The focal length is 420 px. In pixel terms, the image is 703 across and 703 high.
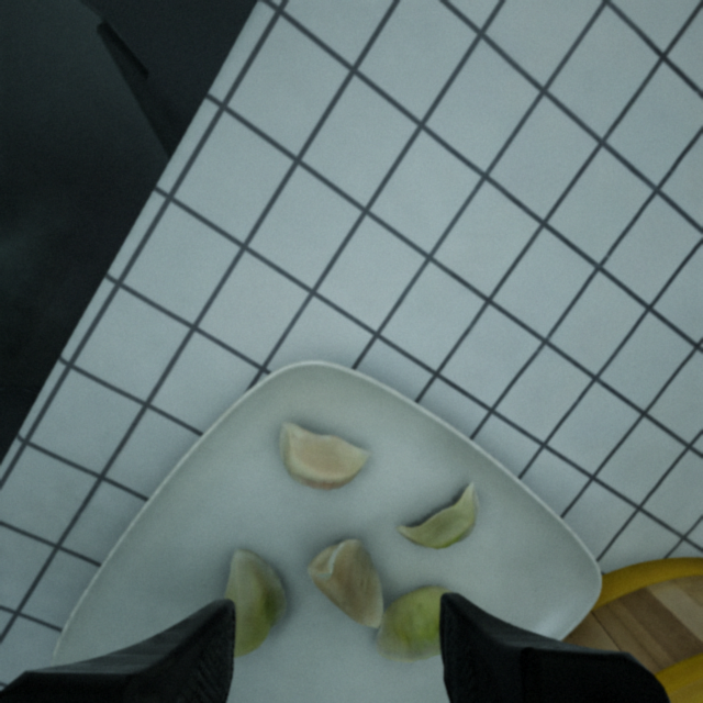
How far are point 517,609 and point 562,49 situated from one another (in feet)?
0.990

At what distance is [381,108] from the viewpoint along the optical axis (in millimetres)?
197

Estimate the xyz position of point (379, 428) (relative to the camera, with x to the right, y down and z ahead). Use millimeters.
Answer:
(15, 41, 222)

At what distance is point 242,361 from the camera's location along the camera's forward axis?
21.6cm

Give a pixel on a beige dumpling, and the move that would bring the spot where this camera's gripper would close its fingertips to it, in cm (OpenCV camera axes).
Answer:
[363, 595], offset (1.0, 3.8, 8.6)

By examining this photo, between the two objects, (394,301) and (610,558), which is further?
(610,558)

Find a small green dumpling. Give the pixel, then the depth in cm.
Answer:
[448, 524], 22.4 cm

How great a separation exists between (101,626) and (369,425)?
175mm

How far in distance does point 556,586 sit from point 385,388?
163 millimetres

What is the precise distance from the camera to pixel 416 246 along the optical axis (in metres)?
0.212

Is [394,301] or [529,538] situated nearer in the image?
[394,301]

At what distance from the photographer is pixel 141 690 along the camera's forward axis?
0.242ft

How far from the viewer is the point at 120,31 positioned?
81.5 centimetres

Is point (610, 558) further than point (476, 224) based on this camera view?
Yes

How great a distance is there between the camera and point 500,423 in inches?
9.33

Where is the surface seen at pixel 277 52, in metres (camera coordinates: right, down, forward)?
(-0.033, -0.133, 0.188)

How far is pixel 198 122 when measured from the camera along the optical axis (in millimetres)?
191

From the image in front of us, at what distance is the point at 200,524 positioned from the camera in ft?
0.735

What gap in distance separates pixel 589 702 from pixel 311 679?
0.236 meters
